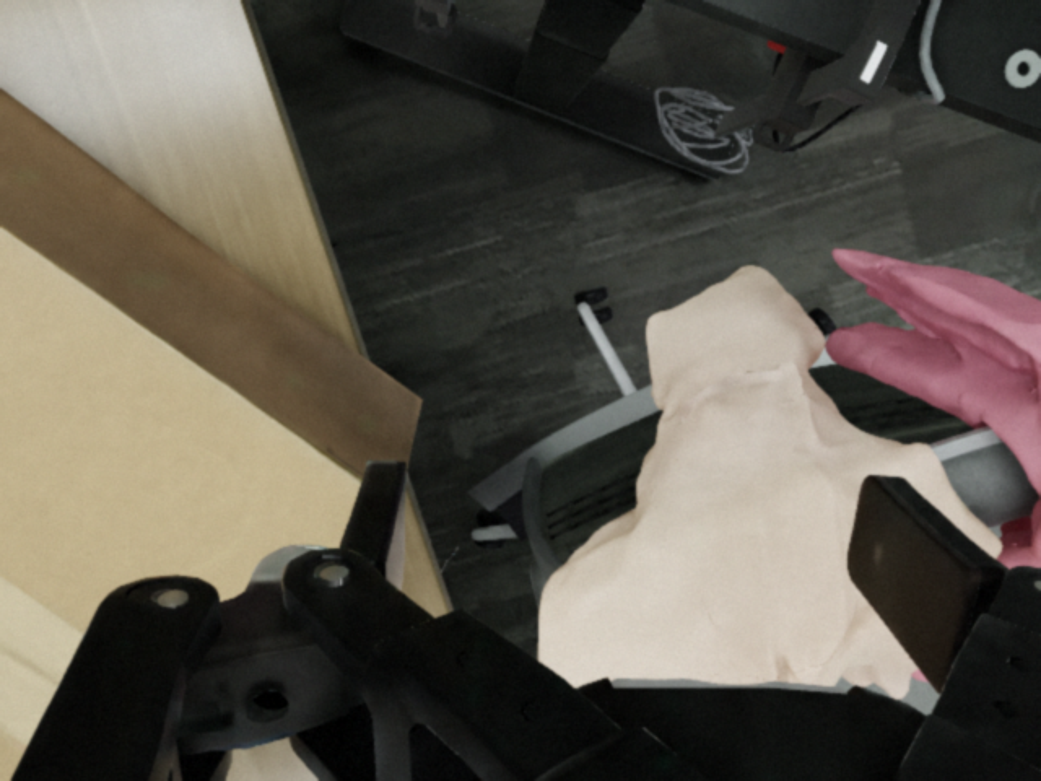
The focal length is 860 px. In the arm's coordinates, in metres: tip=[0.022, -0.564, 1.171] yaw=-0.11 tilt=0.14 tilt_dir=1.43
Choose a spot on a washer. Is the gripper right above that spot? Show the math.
Washer: at (1010, 65)
Where the gripper would land: (489, 254)
Error right in the picture ≈ 0.254 m
Error up in the picture ≈ 0.136 m
Picture right, in the arm's axes = (cos(yaw), sin(yaw)) = (cos(-0.11), sin(-0.11)) = (0.994, -0.110)
Picture up, in the arm's axes = (-sin(yaw), cos(yaw)) = (0.110, 0.994)
Move = error right × picture right + error up × picture up = 0.254 × (0.994, -0.110) + 0.136 × (0.110, 0.994) = (0.267, 0.107) m
Goal = tip + move = (0.022, -0.564) + (0.267, 0.107) = (0.289, -0.457) m
Length of the move = √(0.267² + 0.107²) = 0.288 m
Lined up (within 0.02 m)? 0.288 ≥ 0.02, so no
